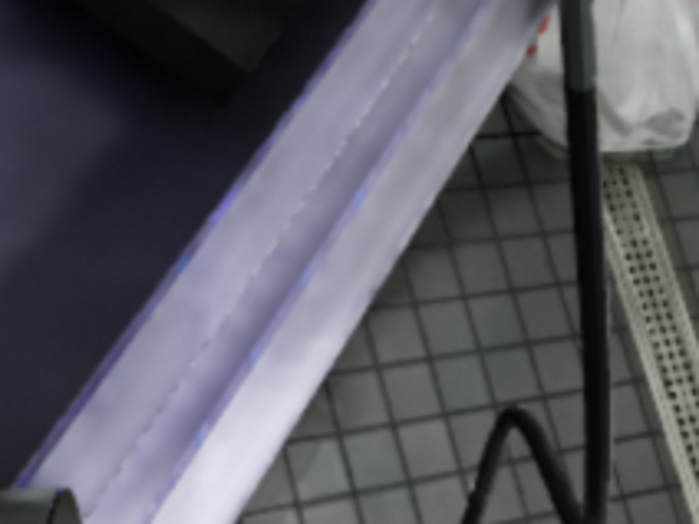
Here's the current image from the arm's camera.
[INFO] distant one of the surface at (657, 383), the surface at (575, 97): The surface at (657, 383).
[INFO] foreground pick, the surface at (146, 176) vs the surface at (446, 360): The surface at (146, 176).
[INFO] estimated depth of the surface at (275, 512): 1.23 metres.
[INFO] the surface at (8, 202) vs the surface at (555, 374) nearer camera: The surface at (8, 202).
